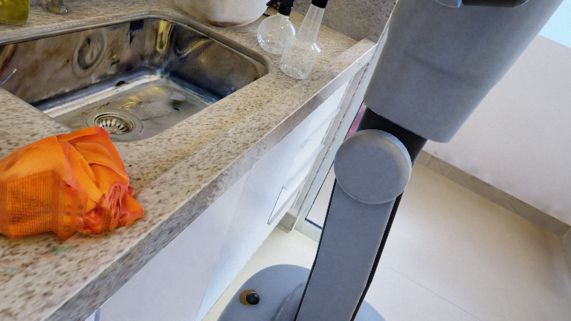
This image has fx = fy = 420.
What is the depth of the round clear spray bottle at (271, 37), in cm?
100.8
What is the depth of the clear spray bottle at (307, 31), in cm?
91.3
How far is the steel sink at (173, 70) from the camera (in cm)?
89.7
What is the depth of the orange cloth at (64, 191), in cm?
41.1
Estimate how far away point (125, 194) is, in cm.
45.2
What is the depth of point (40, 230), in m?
0.429
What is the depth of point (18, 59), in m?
0.762
